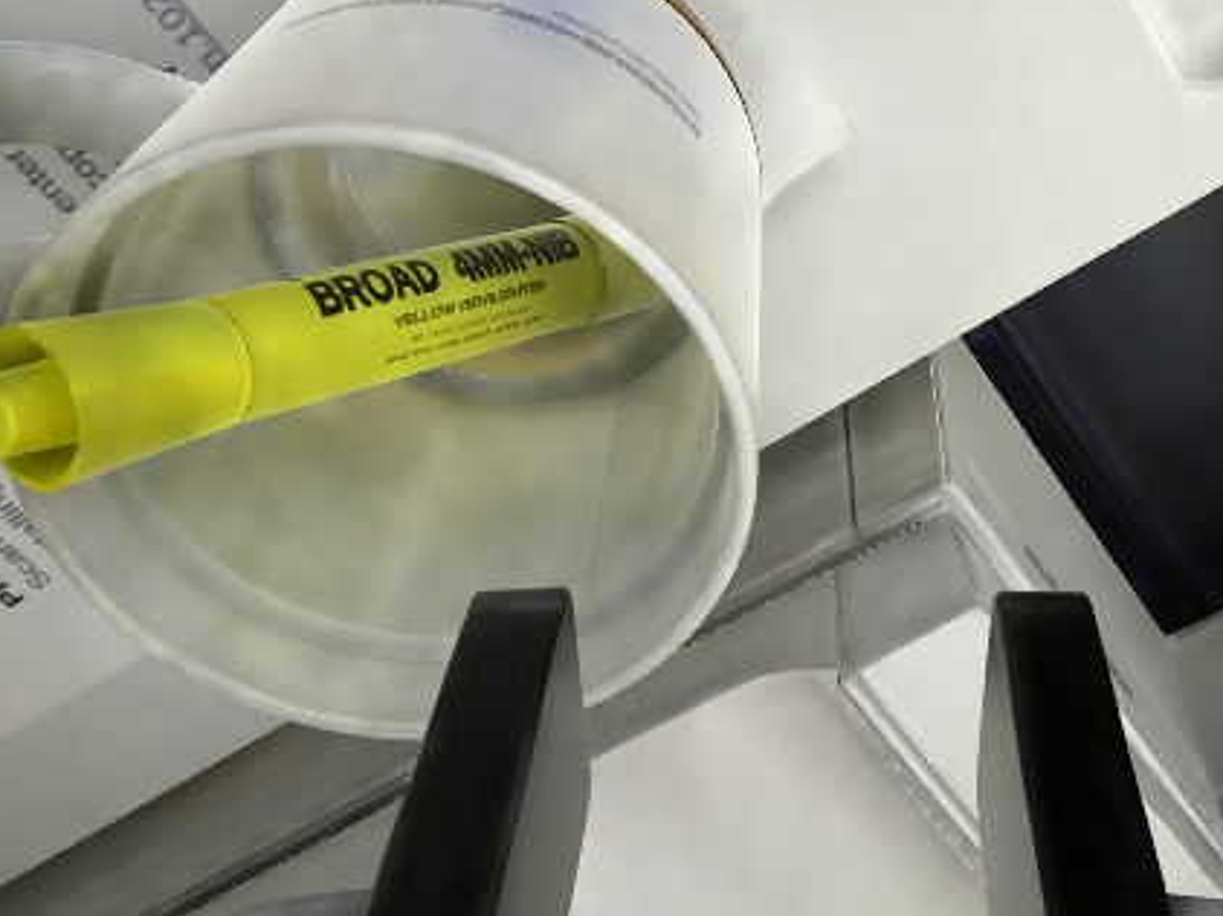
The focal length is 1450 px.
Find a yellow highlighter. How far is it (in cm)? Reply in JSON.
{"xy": [372, 340], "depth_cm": 18.9}
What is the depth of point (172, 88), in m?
0.221
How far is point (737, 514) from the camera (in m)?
0.176
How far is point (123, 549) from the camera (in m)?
0.186
